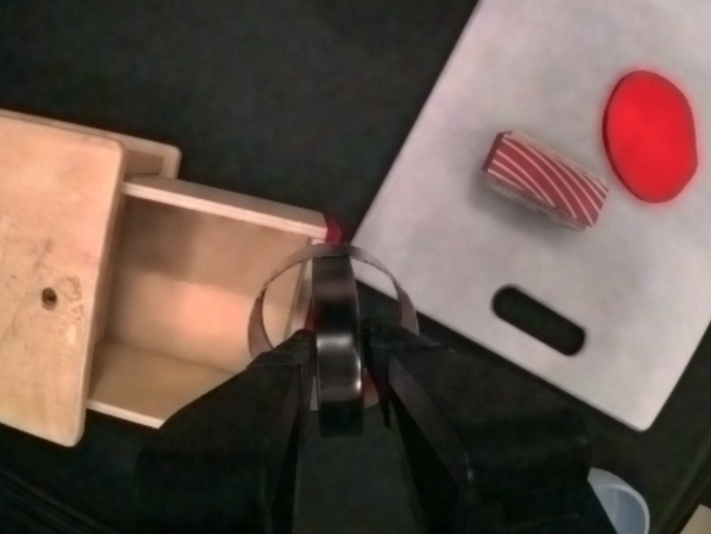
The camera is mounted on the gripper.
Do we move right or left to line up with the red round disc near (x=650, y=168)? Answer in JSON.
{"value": "right"}

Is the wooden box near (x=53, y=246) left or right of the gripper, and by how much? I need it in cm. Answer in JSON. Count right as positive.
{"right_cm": -11.9}

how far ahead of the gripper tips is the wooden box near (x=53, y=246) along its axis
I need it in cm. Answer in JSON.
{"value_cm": 8.1}

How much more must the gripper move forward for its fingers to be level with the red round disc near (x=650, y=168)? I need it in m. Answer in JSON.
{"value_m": 0.179}

